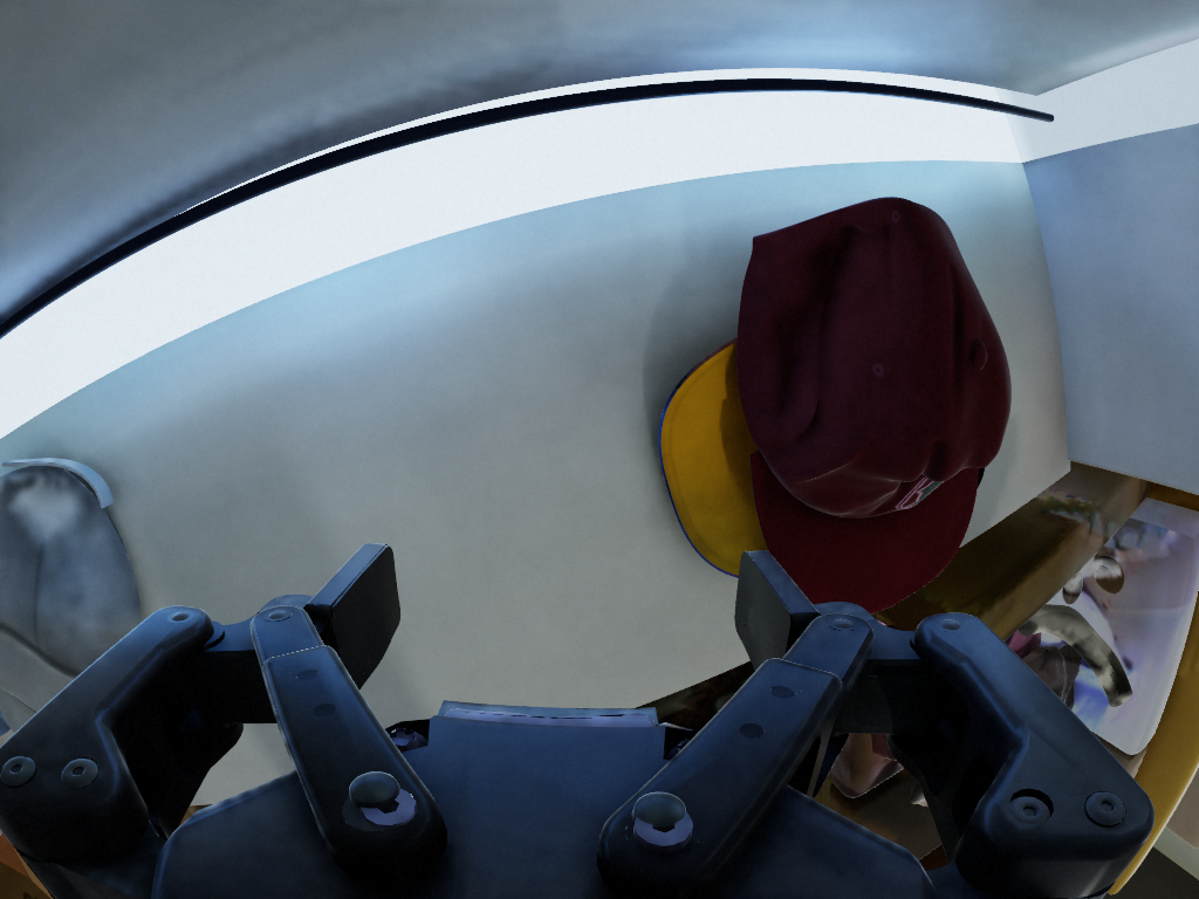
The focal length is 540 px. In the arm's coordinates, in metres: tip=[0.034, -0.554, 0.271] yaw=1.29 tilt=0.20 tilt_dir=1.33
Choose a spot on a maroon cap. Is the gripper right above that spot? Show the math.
Maroon cap: at (851, 451)
Spot straight below the gripper: (523, 456)
Gap right in the image ≈ 0.130 m
Gap up in the image ≈ 0.020 m
Image right, in the arm's axes = (cos(yaw), sin(yaw)) = (cos(1.29), sin(1.29)) = (0.277, 0.961)
Image up, in the arm's axes = (-sin(yaw), cos(yaw)) = (-0.961, 0.277)
Move = gap right × image right + gap up × image up = 0.130 × (0.277, 0.961) + 0.020 × (-0.961, 0.277) = (0.017, 0.130) m
New position = tip + move = (0.034, -0.554) + (0.017, 0.130) = (0.051, -0.424) m
Length of the move = √(0.017² + 0.130²) = 0.131 m
Lined up (within 0.02 m)? 0.131 ≥ 0.02, so no
